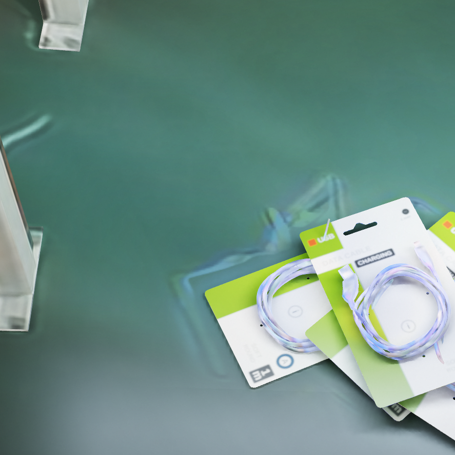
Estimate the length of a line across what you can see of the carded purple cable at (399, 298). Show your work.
Actual span: about 9.9 cm
Edge pixels: (339, 325), (451, 275)
Span in the image = sqrt((451 - 339)^2 + (325 - 275)^2) = 123 px
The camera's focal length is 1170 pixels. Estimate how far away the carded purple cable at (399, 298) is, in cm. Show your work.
Depth = focal length * actual span / span in the image = 1170 * 9.9 / 123 = 94.2 cm
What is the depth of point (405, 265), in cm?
93.3
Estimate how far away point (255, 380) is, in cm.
91.2
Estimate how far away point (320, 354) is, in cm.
92.5
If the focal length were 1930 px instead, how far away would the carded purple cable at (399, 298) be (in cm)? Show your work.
Depth = focal length * actual span / span in the image = 1930 * 9.9 / 123 = 155.3 cm
